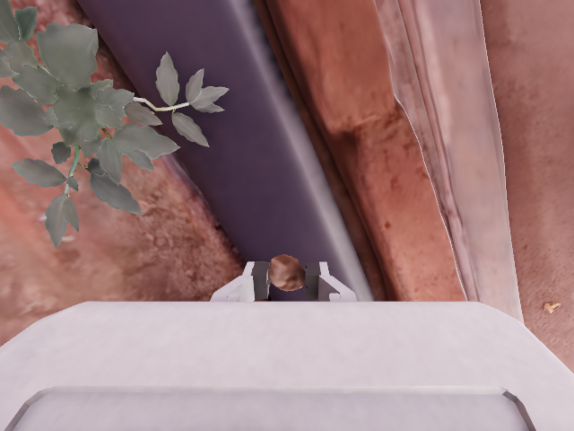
The spot at pixel x=120, y=325 is it farther from camera than the soil clod at x=293, y=274? True or false?
False
How much is the distance from the green seedling at x=72, y=55 to the soil clod at x=293, y=274?
15.0cm
What's the depth of the spot at pixel x=211, y=92 in this frame?
14.8cm
